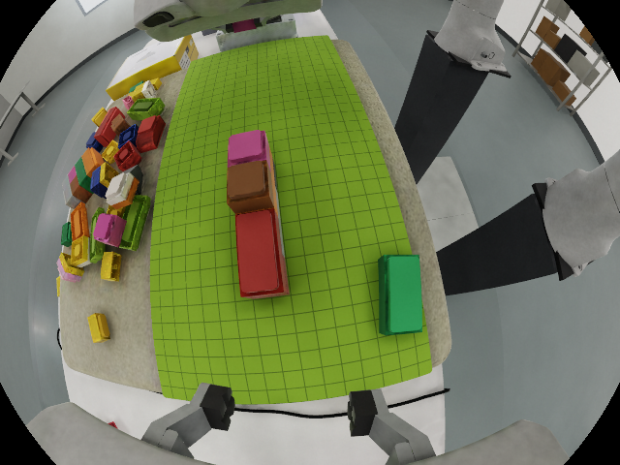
Q1. Is the green toy brick at (395, 295) nearer the camera than the pink toy brick at (115, 229), or is it the reverse? Tell me briefly.
A1. That would be the green toy brick.

Q2. Is the red square toy brick at (128, 155) nearer the camera than the white toy brick at (124, 196), or is it the reverse? Tell me briefly.
A2. That would be the white toy brick.

Q3. Is point (442, 257) nearer the camera than the yellow toy brick at (113, 268), or is it the reverse? Tell me briefly.
A3. That would be the yellow toy brick at (113, 268).

Q4. Is point (453, 303) nearer the camera than point (133, 67), or is it the reverse? Tell me briefly.
A4. That would be point (133, 67).

Q5. Is point (324, 305) nearer the camera than point (84, 189), or is it the reverse? Tell me briefly.
A5. That would be point (324, 305).

Q6. What's the length of the vector from the pink toy brick at (115, 229) to the green toy brick at (395, 295)? Tell me briefly.
A6. Looks like 282 millimetres.

Q7. What is the Euclidean distance between point (324, 305) and the yellow toy brick at (113, 268)? Tell me briefly.
A7. About 236 millimetres.

